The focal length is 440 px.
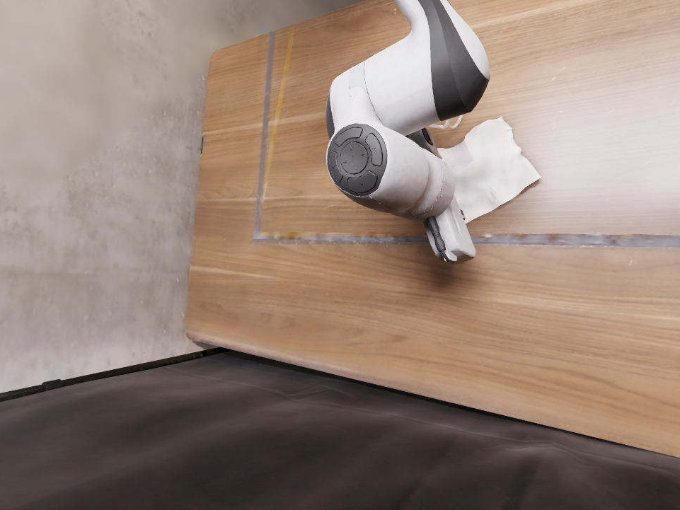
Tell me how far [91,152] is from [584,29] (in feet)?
3.010

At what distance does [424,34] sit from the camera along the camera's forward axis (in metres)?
0.431

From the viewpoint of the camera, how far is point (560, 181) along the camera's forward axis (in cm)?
65.3

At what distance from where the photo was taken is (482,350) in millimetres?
699

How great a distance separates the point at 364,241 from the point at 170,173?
53.6 centimetres

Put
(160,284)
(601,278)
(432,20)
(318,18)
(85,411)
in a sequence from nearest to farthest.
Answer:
(432,20) → (601,278) → (85,411) → (318,18) → (160,284)

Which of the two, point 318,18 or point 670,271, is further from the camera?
point 318,18

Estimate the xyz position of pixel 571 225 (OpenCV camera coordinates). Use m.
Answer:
(0.332, -0.042, 0.641)

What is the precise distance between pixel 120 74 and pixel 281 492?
2.971 ft

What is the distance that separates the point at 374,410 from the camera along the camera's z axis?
28.18 inches

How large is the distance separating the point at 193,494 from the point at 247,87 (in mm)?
881

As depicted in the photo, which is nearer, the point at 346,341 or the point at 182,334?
the point at 346,341

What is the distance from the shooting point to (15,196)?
800 millimetres

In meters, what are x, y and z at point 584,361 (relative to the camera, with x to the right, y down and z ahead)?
(0.338, 0.147, 0.621)

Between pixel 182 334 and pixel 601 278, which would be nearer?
pixel 601 278

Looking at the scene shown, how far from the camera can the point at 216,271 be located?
3.470ft

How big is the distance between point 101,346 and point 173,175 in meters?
0.421

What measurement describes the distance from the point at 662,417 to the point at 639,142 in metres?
0.359

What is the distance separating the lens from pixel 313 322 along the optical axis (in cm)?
88.6

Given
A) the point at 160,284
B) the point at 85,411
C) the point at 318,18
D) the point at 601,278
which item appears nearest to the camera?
the point at 601,278

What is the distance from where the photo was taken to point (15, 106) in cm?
79.2

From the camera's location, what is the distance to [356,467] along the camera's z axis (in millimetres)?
502

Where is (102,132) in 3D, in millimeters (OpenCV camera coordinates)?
(-502, -258, 921)
